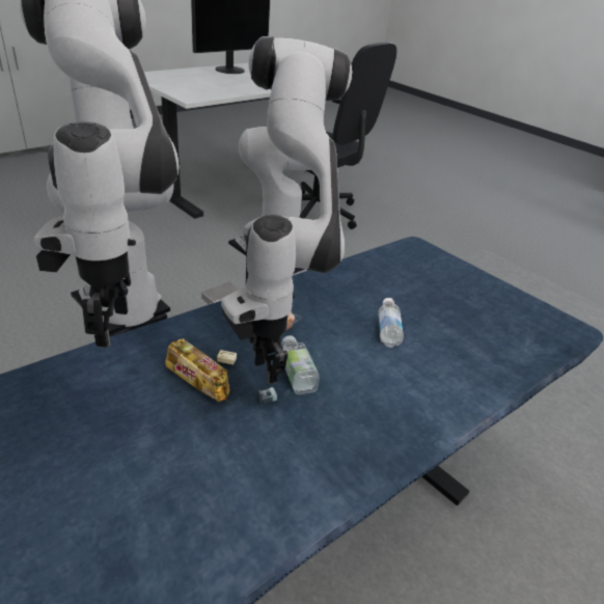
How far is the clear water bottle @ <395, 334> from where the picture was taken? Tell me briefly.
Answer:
Approximately 1.29 m.
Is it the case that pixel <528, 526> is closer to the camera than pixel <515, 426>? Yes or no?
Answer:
yes
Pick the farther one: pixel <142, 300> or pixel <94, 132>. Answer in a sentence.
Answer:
I think pixel <142, 300>.
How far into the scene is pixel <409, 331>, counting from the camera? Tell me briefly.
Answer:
1.38 m from the camera.
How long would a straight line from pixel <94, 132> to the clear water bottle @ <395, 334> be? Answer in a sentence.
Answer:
It's about 0.83 m.
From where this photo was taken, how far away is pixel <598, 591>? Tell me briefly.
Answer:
Close to 1.64 m.
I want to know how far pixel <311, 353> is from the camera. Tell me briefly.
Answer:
Roughly 1.28 m from the viewpoint.
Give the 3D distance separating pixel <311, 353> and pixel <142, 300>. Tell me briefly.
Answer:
Roughly 0.43 m in a straight line.
